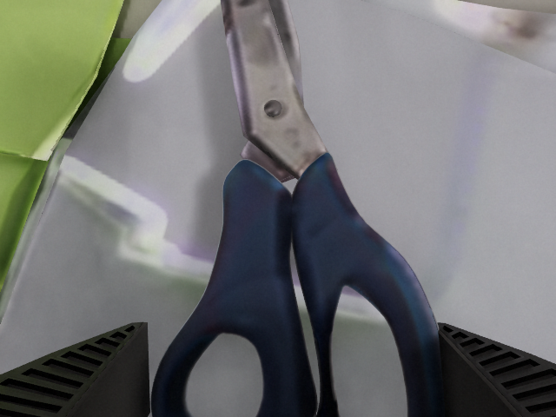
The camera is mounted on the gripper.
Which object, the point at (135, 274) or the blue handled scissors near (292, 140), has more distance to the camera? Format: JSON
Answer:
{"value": "point at (135, 274)"}
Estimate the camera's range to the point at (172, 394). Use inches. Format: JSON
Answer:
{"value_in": 4.7}
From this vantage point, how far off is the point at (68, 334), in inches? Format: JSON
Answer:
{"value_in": 7.5}
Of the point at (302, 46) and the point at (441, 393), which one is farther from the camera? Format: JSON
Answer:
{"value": "point at (302, 46)"}
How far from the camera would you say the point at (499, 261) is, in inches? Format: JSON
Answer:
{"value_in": 8.0}
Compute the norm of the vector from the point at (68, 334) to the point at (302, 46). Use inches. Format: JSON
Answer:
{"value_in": 6.9}
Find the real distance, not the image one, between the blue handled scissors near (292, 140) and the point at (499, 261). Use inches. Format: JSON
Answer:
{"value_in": 5.0}
